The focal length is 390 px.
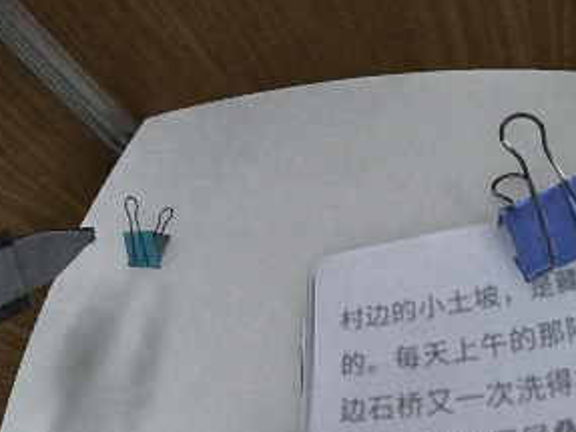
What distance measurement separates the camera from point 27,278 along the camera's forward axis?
0.154 metres

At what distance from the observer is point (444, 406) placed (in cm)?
12.8

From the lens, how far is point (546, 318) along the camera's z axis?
0.125 meters

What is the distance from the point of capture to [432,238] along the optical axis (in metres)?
0.169

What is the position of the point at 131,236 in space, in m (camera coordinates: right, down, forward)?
(-0.125, 0.014, 0.290)

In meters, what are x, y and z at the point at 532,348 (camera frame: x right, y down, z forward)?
(0.095, 0.050, 0.122)

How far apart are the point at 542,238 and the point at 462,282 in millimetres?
40

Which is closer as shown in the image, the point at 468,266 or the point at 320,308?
the point at 468,266

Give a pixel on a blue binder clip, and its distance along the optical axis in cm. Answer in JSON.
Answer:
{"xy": [566, 218], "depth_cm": 13.2}

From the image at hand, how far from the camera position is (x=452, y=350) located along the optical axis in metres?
0.139

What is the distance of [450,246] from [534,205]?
4.3cm

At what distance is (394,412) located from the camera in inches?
5.37

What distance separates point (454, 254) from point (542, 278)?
0.042 m

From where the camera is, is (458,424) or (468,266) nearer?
(458,424)

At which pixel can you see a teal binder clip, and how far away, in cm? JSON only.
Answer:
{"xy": [147, 254], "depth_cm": 28.5}

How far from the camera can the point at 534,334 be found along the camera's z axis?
125 millimetres

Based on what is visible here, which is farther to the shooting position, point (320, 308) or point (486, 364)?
point (320, 308)

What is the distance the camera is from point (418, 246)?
0.171m
